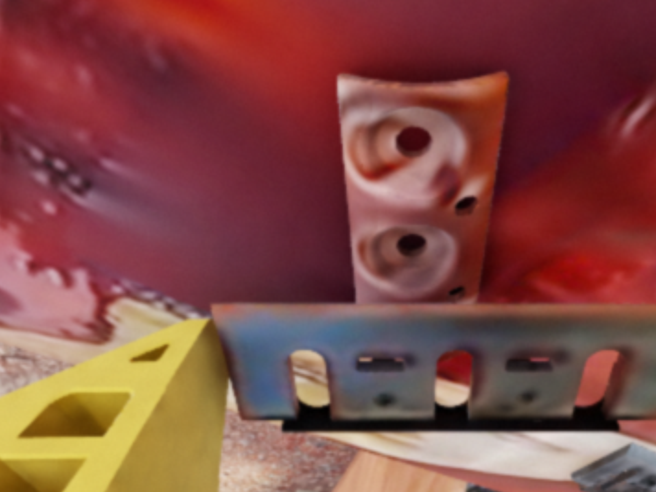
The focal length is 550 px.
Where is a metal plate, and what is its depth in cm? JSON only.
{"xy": [452, 161], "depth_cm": 10.5}
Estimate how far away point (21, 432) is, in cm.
6.9
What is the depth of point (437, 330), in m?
0.09
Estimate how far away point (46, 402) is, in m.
0.07
